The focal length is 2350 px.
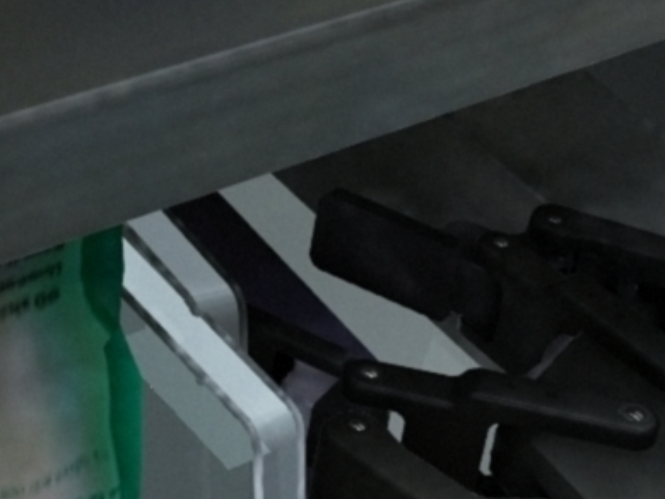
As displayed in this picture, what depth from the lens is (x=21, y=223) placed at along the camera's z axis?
0.299 m

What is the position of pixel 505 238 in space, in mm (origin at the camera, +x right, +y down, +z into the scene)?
(41, -3, 556)

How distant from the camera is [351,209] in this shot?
0.562 meters

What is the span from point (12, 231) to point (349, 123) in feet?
0.195

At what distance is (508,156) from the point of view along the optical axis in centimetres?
64.7

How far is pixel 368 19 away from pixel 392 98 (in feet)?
0.066

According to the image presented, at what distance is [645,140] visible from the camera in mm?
671

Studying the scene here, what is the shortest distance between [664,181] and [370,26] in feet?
1.128

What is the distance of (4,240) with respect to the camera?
11.76 inches

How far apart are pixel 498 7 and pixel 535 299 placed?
20.3 centimetres

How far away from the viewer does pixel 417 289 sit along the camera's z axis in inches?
22.19

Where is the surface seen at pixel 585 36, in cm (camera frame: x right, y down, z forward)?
(4.0, -3.3, 36.7)

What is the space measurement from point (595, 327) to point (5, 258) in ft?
0.813

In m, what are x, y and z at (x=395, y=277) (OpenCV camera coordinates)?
(0.015, 0.007, 0.565)

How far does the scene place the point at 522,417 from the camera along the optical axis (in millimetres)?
496

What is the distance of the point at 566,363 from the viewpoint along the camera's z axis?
52.2 centimetres

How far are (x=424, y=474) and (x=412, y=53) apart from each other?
15.9 cm

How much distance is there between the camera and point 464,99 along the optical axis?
354 mm
